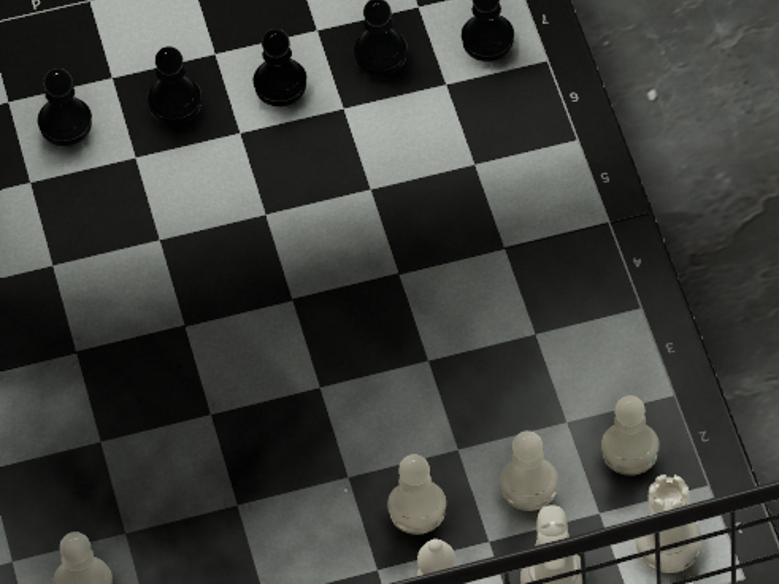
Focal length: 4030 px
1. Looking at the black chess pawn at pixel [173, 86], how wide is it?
The black chess pawn at pixel [173, 86]: about 1.4 centimetres.
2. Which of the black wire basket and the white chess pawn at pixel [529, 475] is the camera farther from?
The white chess pawn is further.
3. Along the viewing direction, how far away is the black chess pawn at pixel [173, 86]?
119.0 centimetres from the camera.
